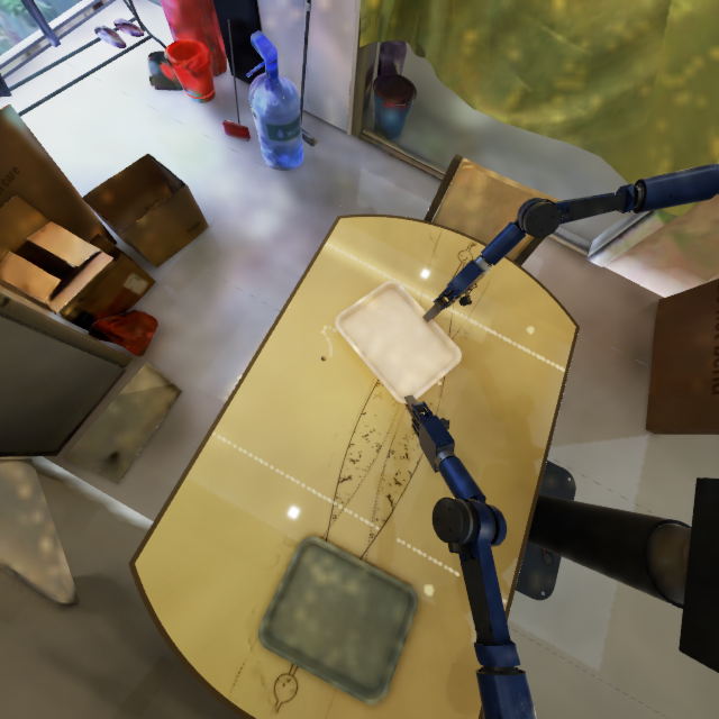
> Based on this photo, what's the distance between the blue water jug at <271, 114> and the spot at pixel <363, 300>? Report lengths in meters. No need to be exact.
The vector from the blue water jug at <271, 114> to the spot at pixel <363, 300> has a length of 1.5 m.
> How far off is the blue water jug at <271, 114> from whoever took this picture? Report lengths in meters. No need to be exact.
The distance from the camera to the blue water jug at <271, 114> is 1.7 m.
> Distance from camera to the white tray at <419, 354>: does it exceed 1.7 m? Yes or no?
No.
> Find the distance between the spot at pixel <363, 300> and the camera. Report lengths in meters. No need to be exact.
The spot at pixel <363, 300> lies at roughly 0.9 m from the camera.
